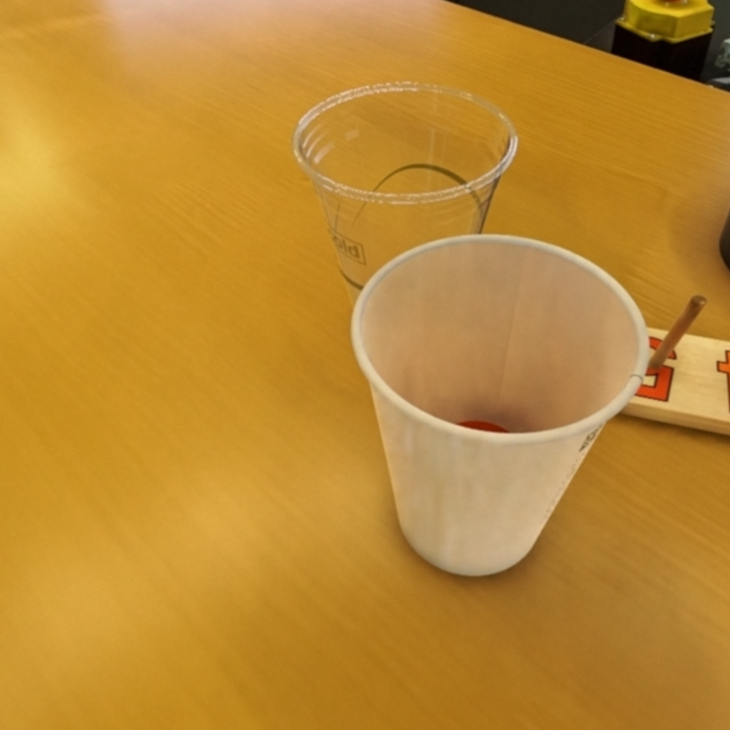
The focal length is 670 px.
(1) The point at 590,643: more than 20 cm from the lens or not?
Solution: Yes
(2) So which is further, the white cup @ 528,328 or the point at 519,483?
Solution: The white cup @ 528,328
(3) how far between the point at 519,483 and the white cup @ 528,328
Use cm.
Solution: 7.2 cm
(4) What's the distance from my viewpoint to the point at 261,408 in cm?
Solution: 32.4 cm
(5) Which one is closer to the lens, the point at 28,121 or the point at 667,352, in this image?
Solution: The point at 667,352
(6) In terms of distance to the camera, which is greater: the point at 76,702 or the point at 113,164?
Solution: The point at 113,164
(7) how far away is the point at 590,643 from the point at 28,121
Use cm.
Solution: 53.4 cm
